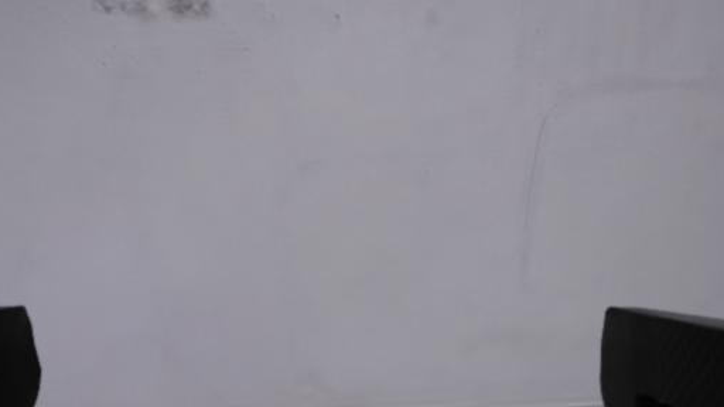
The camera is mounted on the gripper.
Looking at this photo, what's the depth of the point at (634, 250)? about 435 mm
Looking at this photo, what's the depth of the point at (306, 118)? about 385 mm
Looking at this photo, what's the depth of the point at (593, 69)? about 376 mm
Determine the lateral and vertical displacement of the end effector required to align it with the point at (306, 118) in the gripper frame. left 22 mm; down 24 mm
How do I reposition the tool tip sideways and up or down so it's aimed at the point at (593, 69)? right 114 mm; up 1 mm
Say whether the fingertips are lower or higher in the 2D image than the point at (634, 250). lower
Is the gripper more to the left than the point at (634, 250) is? yes
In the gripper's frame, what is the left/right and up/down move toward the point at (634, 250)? right 153 mm; down 105 mm
